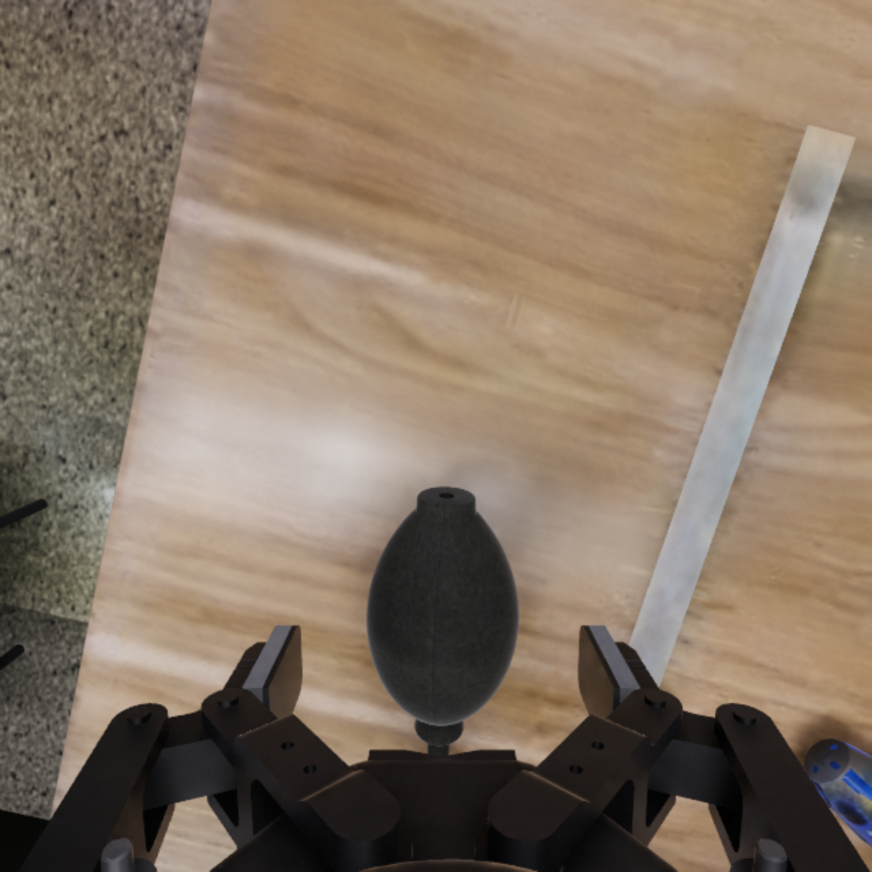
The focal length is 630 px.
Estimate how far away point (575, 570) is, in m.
0.252
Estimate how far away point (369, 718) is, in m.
0.263
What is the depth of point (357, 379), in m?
0.239
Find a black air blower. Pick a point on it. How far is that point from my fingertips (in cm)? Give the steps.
Where the fingertips would meet: pixel (440, 644), depth: about 20.1 cm
Black air blower: pixel (444, 579), depth: about 19.9 cm
Forward = object depth - fingertip depth = 19.9 - 20.1 = -0.2 cm
Right of the fingertips: about 0.1 cm
Down from the fingertips: about -2.1 cm
Distance = sqrt(forward^2 + right^2 + down^2) = sqrt((-0.2)^2 + 0.1^2 + (-2.1)^2) = 2.1 cm
